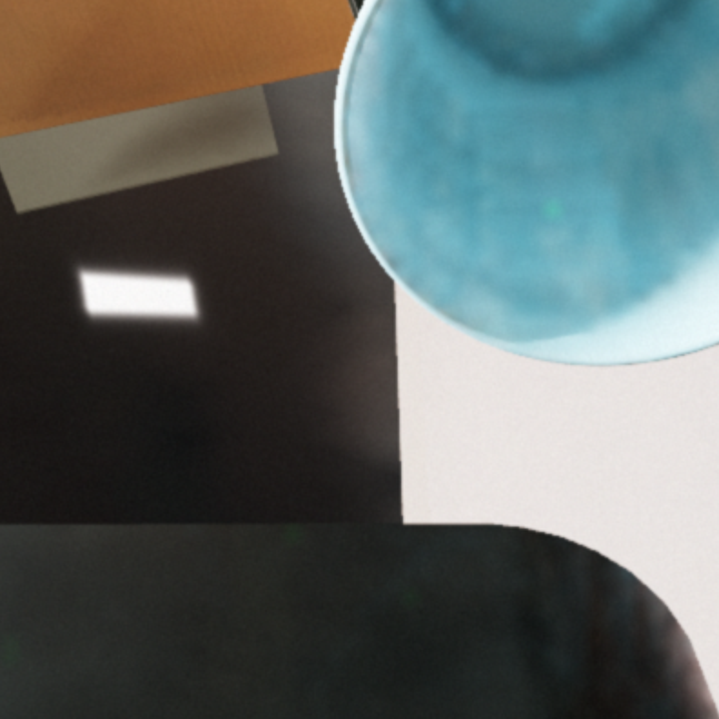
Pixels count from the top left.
the camera and the blue cup at pixel (585,17) less than 50 centimeters apart?
1. Yes
2. No
1
The surface at (295,2): less than 61 centimeters from camera?
1. Yes
2. No
2
Find the distance between the surface at (149,6) and the camera.
1. 23.3 centimeters
2. 48.6 centimeters
3. 101.5 centimeters
3
